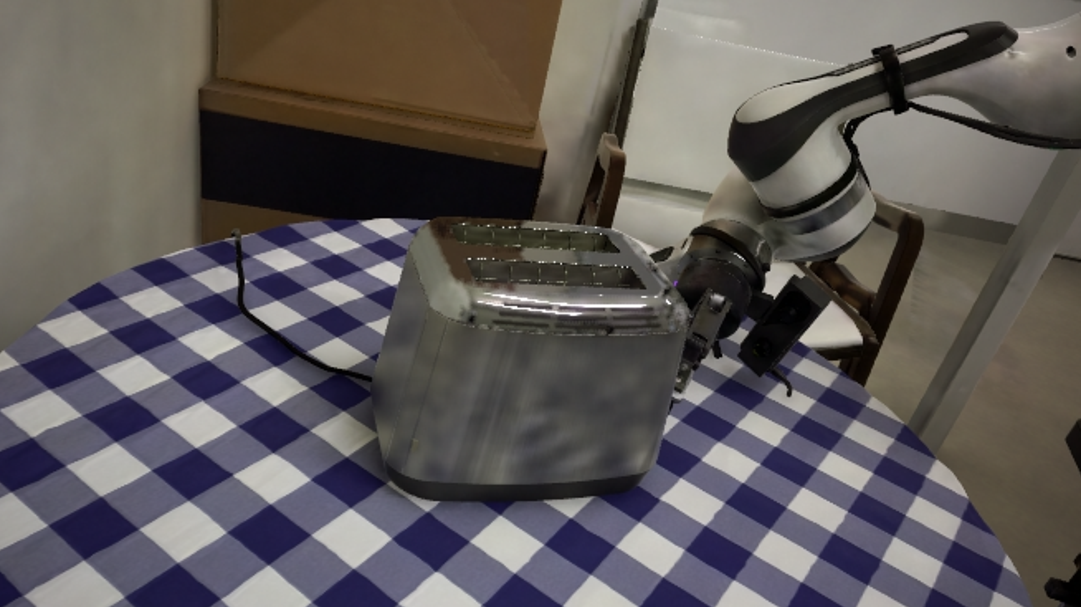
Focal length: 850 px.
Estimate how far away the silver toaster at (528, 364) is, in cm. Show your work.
Physical span ≈ 24.0 cm
Edge pixels: (380, 353), (675, 375)
Apparent span = √((675 - 380)² + (375 - 353)²) = 296 px
Depth = focal length · physical span / apparent span = 850 · 24.0 / 296 = 68.9 cm
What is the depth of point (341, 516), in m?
0.645
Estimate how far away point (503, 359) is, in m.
0.614
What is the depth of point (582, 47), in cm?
173.0
